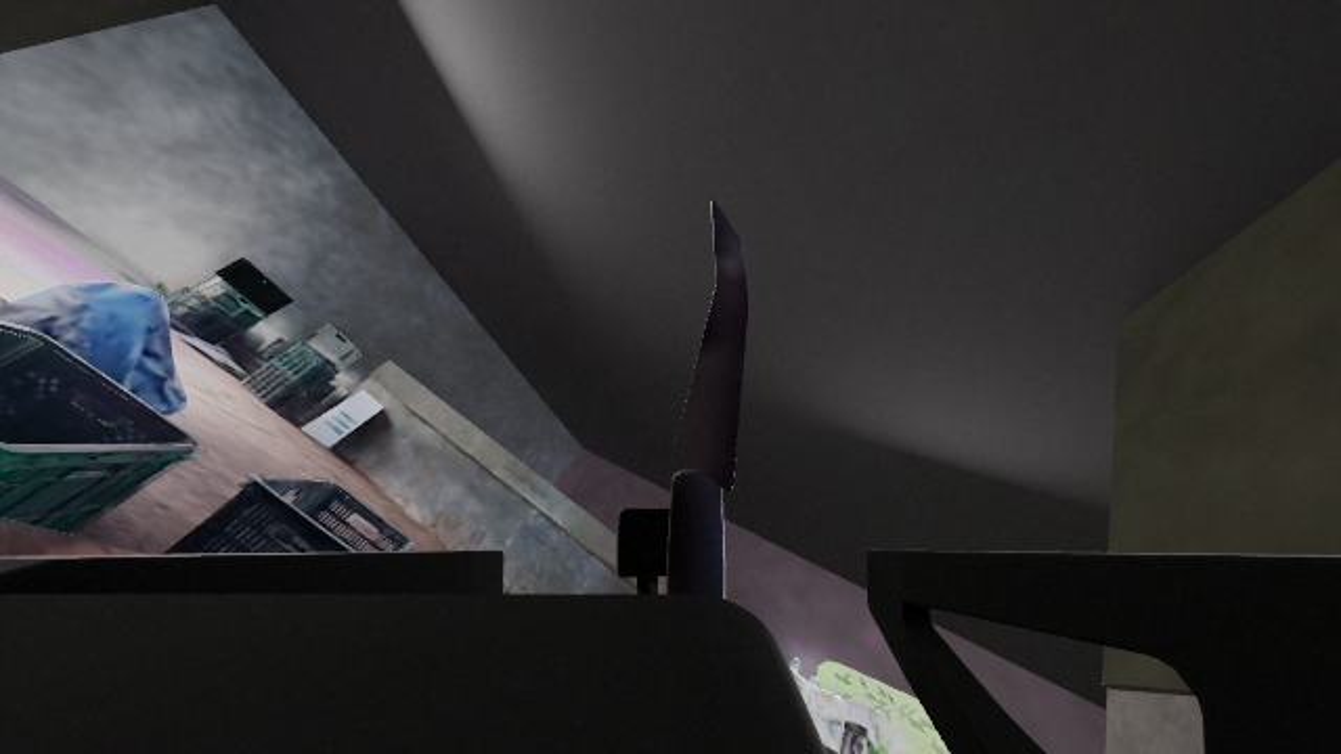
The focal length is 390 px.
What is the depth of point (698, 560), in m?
0.140
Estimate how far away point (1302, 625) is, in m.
0.032
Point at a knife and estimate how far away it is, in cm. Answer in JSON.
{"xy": [723, 344], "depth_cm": 16.6}
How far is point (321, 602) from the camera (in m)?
0.023
